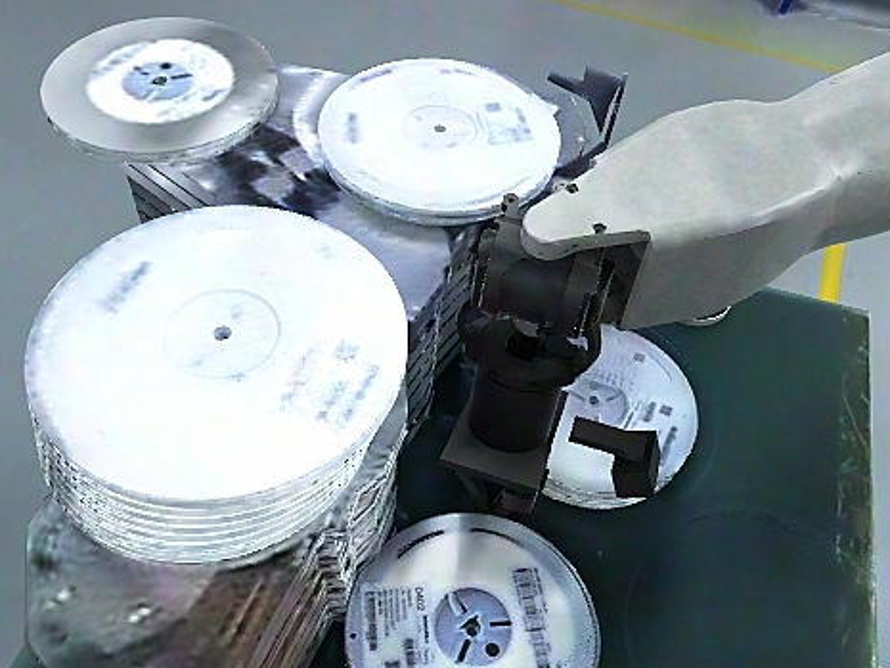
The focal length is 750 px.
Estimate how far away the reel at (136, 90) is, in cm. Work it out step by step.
Physical size ≈ 17.8 cm
Opposite edges: (40, 90), (278, 90)
Apparent size = 278 − 40 = 238 px
Depth = focal length × physical size / apparent size = 750 × 17.8 / 238 = 56.1 cm
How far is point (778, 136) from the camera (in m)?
0.416
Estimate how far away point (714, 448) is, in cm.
64.4
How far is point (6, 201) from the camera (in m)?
1.773
